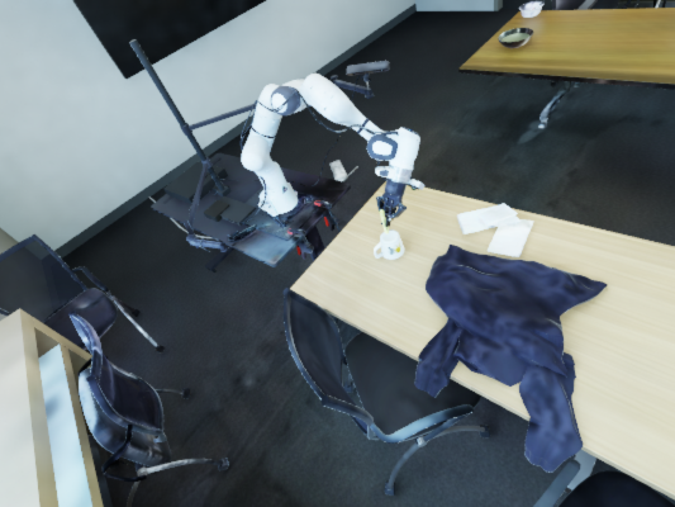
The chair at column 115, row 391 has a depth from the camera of five feet.
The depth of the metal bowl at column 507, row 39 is eight feet.
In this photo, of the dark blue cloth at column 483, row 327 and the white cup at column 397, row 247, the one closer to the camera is the dark blue cloth.
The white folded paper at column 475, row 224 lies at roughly five feet from the camera.
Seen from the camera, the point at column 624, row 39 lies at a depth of seven feet.
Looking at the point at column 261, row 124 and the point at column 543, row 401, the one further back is the point at column 261, row 124.
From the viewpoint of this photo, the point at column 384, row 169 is four feet away.
